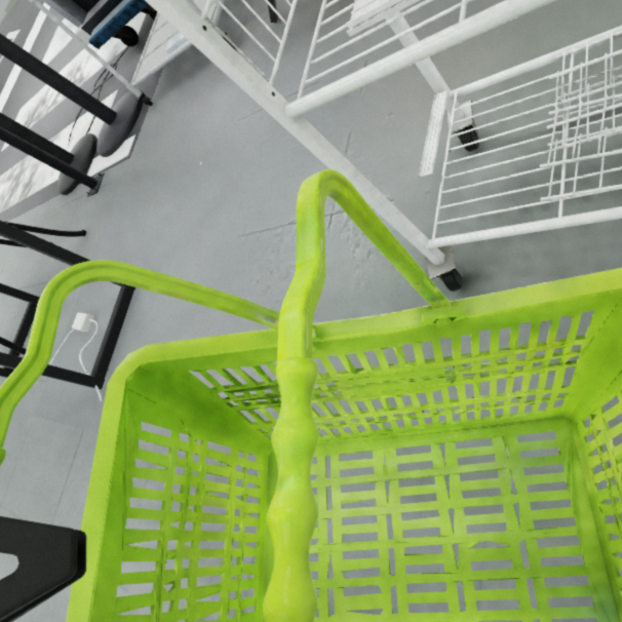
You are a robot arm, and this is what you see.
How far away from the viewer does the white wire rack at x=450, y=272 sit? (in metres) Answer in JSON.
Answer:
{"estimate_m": 0.663}
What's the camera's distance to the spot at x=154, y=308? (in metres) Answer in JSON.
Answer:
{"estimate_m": 1.339}
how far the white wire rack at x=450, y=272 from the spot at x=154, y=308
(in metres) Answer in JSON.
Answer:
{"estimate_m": 0.918}
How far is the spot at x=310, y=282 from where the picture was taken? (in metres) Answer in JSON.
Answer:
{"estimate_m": 0.142}
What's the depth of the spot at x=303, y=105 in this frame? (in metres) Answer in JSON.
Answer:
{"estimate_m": 0.438}
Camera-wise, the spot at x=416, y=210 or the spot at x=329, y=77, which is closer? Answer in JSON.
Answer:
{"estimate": "spot at x=416, y=210"}
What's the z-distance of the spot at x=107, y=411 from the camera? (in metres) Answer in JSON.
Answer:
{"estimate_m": 0.310}
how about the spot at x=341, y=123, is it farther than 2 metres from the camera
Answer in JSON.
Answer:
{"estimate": false}
